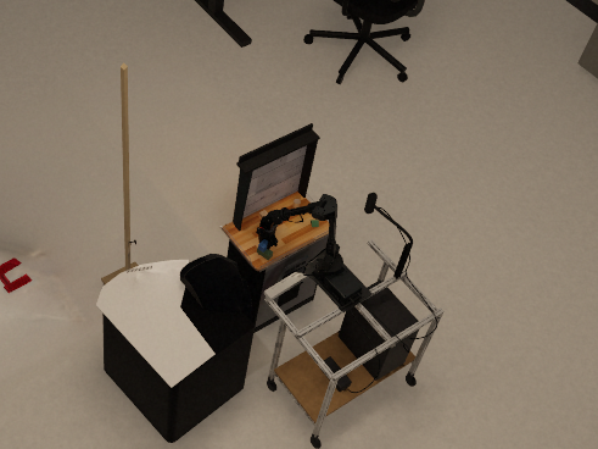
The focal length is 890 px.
### The white-topped black box at x=161, y=350 width in m?
0.7 m

